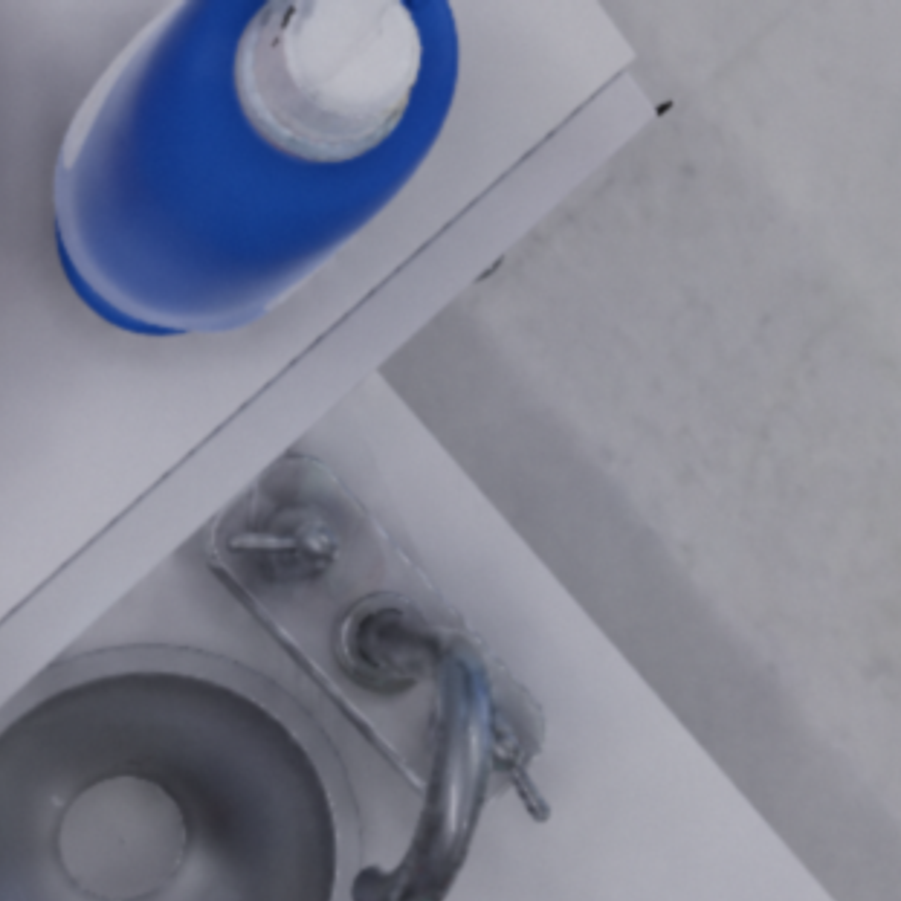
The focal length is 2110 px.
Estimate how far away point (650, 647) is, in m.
1.318
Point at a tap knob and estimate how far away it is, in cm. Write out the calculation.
Location: (282, 546)
Edges: (266, 513), (306, 579)
Apparent span = √((306 − 266)² + (579 − 513)²) = 77 px
Real span ≈ 2.8 cm
Depth = focal length × real span ÷ apparent span = 2110 × 2.8 ÷ 77 = 76.7 cm
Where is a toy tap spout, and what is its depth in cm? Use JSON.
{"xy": [415, 870], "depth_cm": 66.1}
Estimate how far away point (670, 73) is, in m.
1.312
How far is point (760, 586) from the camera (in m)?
1.344
